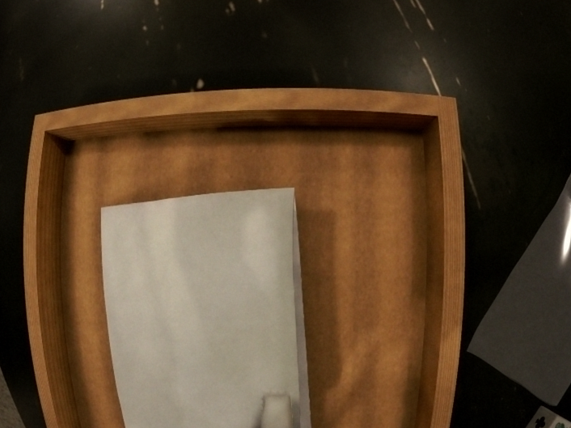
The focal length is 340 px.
The camera sees the clear packet @ (564, 296) at a depth of 0.110m.
The straight-line distance between the wooden tray wall @ (443, 235) and point (146, 364) is 0.115m.
Along the camera's viewing axis, point (27, 66) is 0.147m out.
